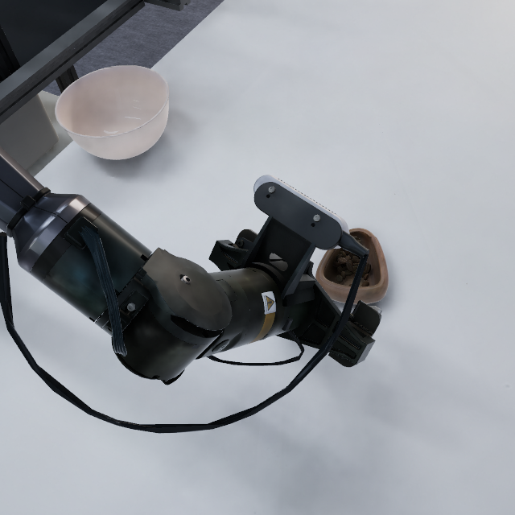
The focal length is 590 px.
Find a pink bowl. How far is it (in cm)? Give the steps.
Location: (113, 121)
Edge pixels: (54, 112), (167, 112)
Size in the image = 167 − 54 = 113 px
Actual size ≈ 14.6 cm
Distance from the camera = focal length × actual size / size in the image = 590 × 14.6 / 113 = 76.2 cm
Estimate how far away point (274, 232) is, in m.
0.456
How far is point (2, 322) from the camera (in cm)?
65.2
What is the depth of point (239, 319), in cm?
39.7
